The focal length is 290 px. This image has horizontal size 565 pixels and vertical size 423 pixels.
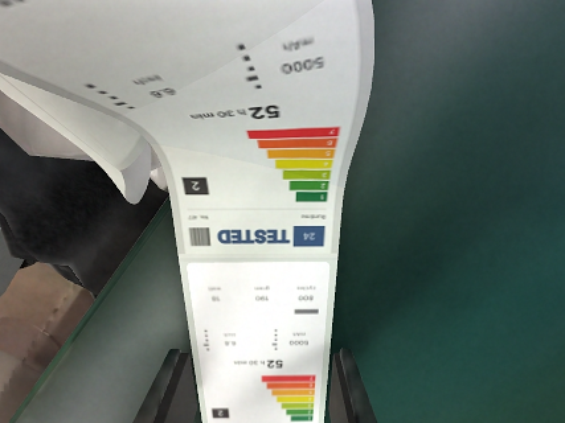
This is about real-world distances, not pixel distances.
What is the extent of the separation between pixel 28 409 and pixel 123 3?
0.171 metres

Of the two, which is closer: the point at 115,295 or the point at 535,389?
the point at 115,295

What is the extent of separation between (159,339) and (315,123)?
102mm

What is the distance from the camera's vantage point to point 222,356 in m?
0.109

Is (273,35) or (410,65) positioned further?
(410,65)

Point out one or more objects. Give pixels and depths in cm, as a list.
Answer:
- white label strip (228, 134): 6.8 cm

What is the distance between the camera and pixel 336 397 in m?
0.095

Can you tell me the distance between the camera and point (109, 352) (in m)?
0.115

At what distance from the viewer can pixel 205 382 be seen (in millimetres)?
114

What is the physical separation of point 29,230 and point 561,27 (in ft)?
1.181

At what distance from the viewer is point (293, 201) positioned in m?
0.087

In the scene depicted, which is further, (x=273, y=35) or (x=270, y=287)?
(x=270, y=287)

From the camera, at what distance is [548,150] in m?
0.089

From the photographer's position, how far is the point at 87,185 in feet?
1.110

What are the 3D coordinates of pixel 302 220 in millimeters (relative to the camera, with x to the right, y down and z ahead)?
(6, 3, 90)

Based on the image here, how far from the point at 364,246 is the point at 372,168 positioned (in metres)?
0.027

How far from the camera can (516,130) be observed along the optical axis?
0.284 feet

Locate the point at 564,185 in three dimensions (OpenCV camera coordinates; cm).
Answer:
(9.0, -0.8, 9.3)
